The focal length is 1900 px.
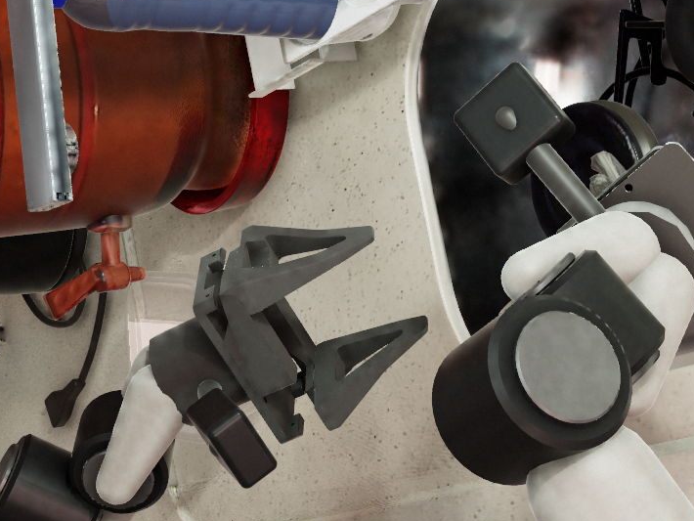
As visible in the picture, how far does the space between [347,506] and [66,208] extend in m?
0.294

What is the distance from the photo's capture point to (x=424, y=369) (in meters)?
1.286

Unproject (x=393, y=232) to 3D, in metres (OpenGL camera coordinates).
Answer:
(0.032, 0.019, -1.303)

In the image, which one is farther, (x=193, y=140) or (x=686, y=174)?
(x=193, y=140)

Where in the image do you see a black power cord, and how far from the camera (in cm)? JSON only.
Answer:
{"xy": [58, 399], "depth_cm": 170.2}

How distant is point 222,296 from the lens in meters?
1.029

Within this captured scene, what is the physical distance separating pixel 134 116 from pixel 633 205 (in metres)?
0.520

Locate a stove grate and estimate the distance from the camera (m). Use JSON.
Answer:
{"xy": [656, 62], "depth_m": 1.195}

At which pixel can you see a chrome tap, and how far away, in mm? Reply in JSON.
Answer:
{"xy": [35, 90], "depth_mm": 882}

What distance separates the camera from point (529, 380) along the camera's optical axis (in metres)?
0.725

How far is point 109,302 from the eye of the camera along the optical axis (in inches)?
64.28

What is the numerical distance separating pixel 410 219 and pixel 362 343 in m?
0.207

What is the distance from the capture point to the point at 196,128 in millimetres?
1352

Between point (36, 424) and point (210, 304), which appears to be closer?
point (210, 304)

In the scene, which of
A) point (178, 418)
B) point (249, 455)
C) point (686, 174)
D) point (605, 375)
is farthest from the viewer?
point (178, 418)

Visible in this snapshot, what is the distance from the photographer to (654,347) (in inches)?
31.14

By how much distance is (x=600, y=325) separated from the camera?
2.470ft

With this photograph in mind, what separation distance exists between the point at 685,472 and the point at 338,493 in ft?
1.193

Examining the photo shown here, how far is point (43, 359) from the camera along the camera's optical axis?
1.747 meters

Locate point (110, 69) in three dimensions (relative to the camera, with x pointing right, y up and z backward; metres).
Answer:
(-0.161, 0.130, -1.297)
